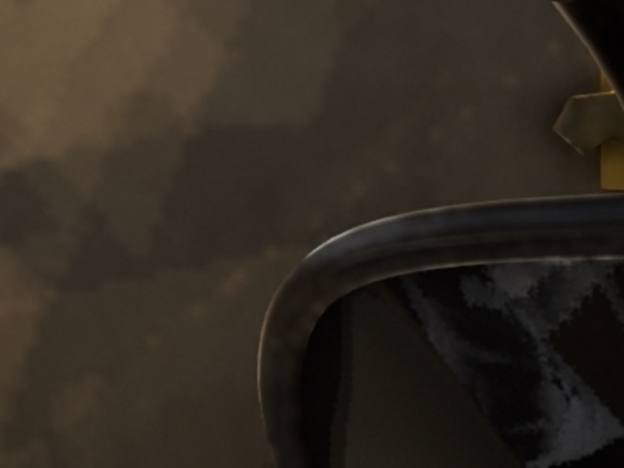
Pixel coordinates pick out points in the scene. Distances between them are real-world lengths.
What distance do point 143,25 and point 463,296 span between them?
0.296ft

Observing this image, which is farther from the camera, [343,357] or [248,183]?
[248,183]

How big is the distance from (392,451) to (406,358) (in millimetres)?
11

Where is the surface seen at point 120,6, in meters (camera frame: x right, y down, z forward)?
(-0.025, -0.029, 0.155)

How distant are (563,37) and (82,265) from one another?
7.4cm

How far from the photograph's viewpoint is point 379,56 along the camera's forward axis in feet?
0.54

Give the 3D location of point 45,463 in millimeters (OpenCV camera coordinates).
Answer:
(-36, 31, 164)

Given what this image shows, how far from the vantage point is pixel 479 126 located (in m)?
0.17

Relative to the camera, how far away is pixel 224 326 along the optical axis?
166 mm

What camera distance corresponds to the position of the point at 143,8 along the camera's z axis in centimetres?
15.6

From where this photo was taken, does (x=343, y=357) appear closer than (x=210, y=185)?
Yes

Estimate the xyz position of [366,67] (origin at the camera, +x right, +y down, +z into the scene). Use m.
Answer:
(0.007, -0.023, 0.164)

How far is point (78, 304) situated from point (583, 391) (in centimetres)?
9.7

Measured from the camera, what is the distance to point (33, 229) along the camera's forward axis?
158mm

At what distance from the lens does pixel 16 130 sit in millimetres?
155

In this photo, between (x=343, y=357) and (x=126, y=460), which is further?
(x=126, y=460)

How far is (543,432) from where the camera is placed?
80 mm

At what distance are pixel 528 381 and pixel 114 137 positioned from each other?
0.09 m

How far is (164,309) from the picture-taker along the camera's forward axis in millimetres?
164

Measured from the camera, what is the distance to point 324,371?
9.1cm

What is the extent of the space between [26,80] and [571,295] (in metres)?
0.10
